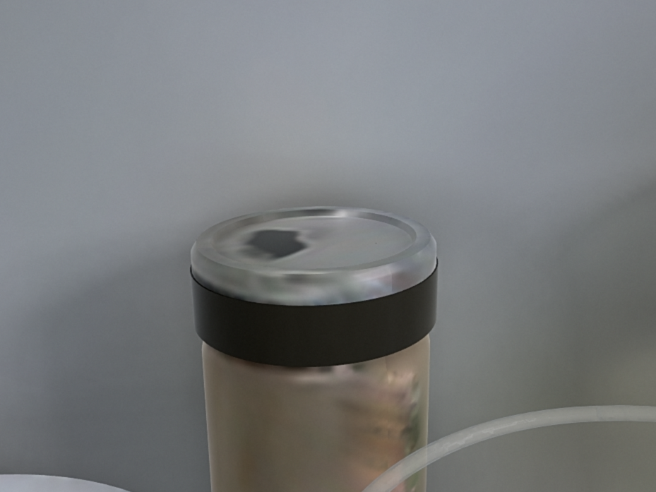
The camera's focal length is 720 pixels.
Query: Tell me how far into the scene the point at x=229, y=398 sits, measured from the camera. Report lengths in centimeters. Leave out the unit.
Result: 15.7
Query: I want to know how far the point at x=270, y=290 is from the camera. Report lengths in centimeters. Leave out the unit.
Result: 14.3
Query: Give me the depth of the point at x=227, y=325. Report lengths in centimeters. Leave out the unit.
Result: 15.0
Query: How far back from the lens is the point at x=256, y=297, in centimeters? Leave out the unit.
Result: 14.4
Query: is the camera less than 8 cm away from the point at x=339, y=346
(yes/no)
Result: no
